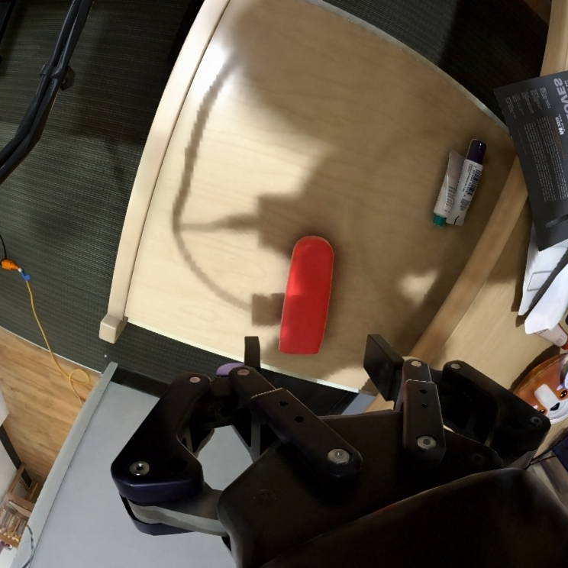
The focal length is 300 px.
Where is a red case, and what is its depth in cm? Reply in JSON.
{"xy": [310, 281], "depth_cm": 25.1}
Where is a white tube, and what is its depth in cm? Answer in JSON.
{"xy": [446, 195], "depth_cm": 22.3}
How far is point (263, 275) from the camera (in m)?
0.271
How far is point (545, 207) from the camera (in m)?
0.150
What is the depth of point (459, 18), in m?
0.605
